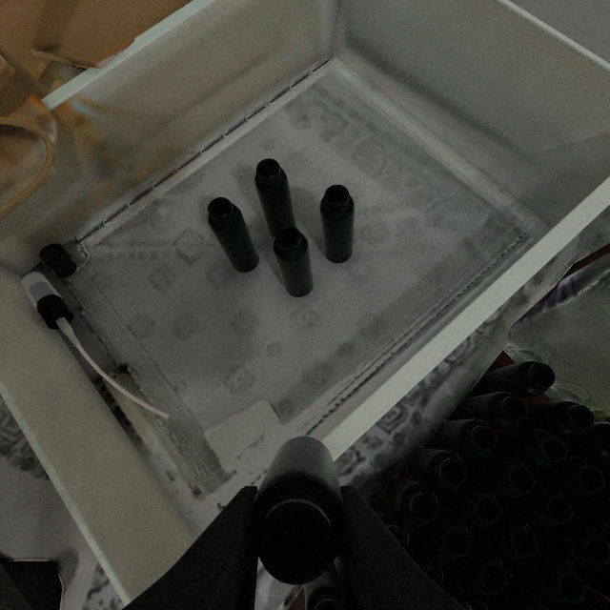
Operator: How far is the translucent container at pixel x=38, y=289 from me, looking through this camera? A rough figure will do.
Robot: It's 11 in away.
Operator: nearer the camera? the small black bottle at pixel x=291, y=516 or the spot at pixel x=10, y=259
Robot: Looks like the small black bottle at pixel x=291, y=516.
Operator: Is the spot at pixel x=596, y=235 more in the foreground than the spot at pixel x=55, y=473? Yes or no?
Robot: No.
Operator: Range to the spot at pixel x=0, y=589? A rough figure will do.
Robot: The depth is 15 in.
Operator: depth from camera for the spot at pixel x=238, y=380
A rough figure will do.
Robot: Roughly 10 in.
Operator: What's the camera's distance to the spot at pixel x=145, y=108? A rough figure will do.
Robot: I'd say 10 in.
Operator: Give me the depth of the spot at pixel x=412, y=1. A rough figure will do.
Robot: It's about 10 in away.
